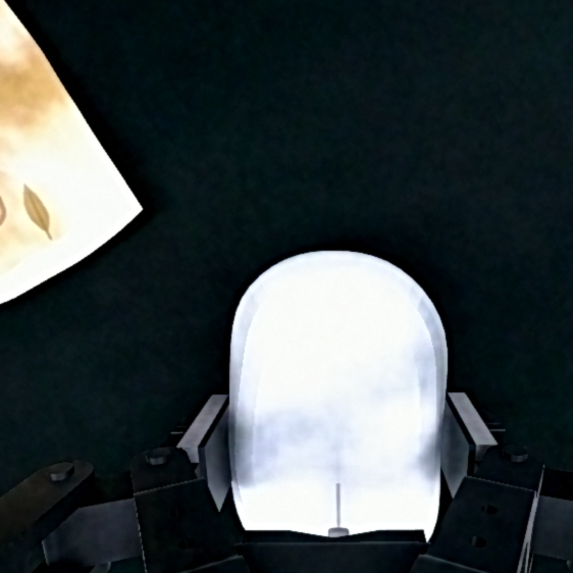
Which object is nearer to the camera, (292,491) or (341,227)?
(292,491)

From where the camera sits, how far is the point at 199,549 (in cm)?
6.9

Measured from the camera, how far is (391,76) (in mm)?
150

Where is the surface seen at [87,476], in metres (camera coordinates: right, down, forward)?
(-0.040, 0.039, 0.102)

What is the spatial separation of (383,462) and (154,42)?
0.130 metres

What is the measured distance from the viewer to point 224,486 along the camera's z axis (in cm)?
13.1

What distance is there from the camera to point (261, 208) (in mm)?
159

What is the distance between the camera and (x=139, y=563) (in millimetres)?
184

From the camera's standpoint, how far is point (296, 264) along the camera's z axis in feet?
0.419

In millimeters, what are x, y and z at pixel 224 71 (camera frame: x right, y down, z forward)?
(-16, -58, 155)

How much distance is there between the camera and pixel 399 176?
15.3cm

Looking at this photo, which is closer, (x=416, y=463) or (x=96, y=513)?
(x=96, y=513)

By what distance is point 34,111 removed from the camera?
0.509 feet

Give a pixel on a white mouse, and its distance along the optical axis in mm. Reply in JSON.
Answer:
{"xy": [355, 411], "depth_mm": 119}

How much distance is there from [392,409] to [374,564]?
0.051 metres

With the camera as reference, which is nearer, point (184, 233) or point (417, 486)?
point (417, 486)

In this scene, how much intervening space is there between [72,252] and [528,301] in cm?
14.0

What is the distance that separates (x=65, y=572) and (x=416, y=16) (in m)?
0.161
